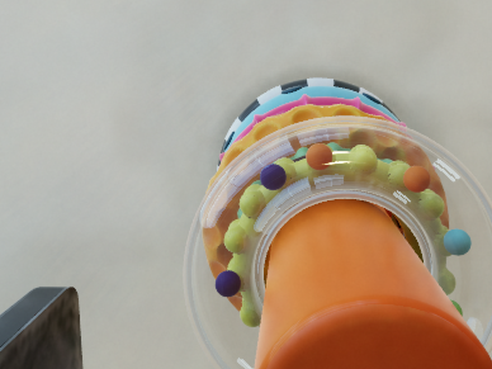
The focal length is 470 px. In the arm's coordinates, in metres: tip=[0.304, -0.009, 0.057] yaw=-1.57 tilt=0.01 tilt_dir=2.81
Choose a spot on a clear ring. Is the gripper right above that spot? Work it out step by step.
Clear ring: pixel (429, 178)
Going straight down, the gripper lands at: (305, 169)
Offset right in the image ≈ 0.025 m
Offset up in the image ≈ 0.023 m
Image right, in the arm's axes = (cos(yaw), sin(yaw)) = (cos(-1.57), sin(-1.57)) = (0.001, -1.000)
Image up, in the arm's axes = (-sin(yaw), cos(yaw)) = (1.000, 0.001)
Move = offset right × image right + offset up × image up = 0.025 × (0.001, -1.000) + 0.023 × (1.000, 0.001) = (0.023, -0.025) m
Goal = tip + move = (0.304, -0.009) + (0.023, -0.025) = (0.327, -0.034) m
Length of the move = √(0.023² + (-0.025)²) = 0.034 m
Lined up (within 0.02 m)? 0.034 ≥ 0.02, so no
